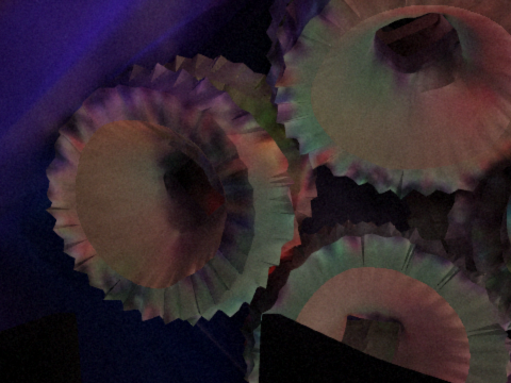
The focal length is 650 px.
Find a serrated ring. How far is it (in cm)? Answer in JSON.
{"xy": [100, 217], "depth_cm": 17.3}
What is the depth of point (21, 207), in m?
0.204
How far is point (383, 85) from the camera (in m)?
0.164
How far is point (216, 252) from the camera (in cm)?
15.7
